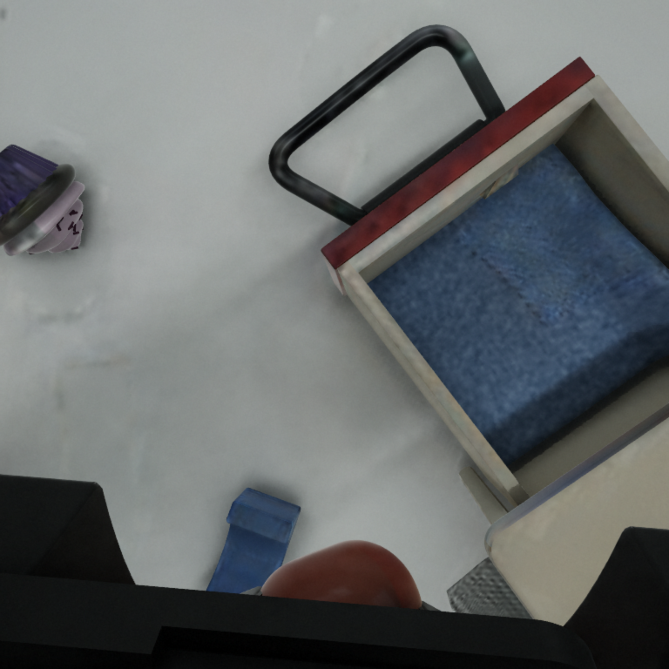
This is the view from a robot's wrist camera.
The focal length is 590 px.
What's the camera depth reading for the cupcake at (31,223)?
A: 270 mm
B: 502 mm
A

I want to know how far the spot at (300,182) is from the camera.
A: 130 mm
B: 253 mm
B

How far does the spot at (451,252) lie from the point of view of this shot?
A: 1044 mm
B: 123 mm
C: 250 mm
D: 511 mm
C

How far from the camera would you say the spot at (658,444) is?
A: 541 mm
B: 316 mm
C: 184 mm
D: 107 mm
C

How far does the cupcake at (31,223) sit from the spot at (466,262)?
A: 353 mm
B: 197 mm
B

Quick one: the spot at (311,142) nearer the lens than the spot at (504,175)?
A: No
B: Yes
A

